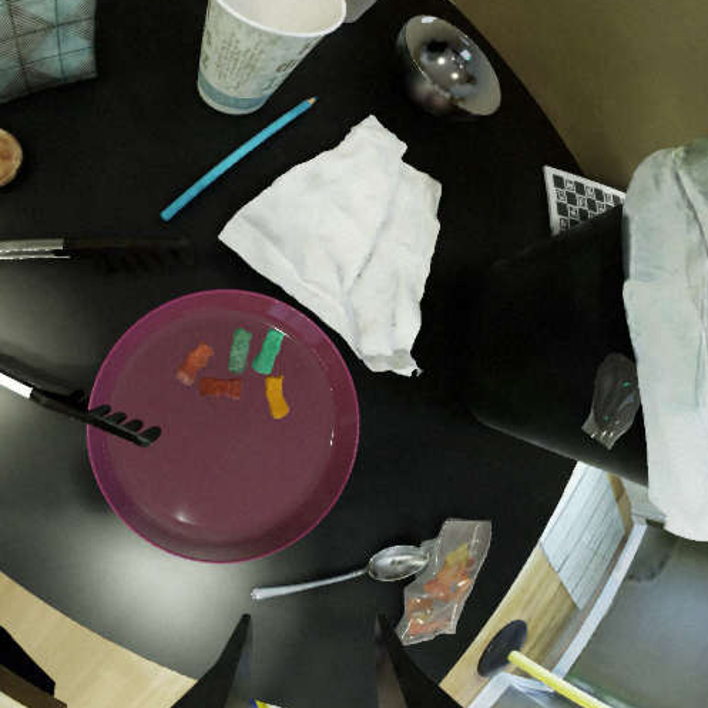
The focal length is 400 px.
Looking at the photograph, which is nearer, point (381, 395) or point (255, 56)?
point (255, 56)

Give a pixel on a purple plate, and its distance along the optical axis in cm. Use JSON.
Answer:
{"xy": [205, 496], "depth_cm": 25.4}

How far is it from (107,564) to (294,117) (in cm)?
37.4

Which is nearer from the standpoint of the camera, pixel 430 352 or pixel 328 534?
pixel 328 534

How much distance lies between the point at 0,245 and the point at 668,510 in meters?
0.427

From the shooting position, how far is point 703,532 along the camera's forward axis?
0.160 meters

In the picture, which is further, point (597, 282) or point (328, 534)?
point (328, 534)

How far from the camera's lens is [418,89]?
30.5 centimetres

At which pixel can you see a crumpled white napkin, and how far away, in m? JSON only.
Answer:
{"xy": [297, 230], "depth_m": 0.287}

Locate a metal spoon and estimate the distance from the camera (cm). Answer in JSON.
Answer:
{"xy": [382, 561], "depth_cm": 32.9}

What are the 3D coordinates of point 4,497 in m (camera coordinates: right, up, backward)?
(-0.231, -0.101, -0.185)

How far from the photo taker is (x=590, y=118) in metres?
0.447

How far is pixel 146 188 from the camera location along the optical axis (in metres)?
0.236

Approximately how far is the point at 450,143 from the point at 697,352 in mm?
332

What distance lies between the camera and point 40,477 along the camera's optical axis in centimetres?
20.0

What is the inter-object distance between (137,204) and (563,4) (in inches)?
21.81

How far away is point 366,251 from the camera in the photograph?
0.997ft

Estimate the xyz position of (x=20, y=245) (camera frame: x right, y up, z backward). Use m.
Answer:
(-0.196, 0.064, -0.174)

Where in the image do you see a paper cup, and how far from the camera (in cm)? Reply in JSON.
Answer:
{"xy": [259, 49], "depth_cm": 18.3}

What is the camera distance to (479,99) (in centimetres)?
35.9

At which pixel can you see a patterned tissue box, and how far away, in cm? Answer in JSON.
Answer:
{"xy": [7, 16], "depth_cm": 10.5}

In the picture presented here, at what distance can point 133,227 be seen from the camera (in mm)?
233
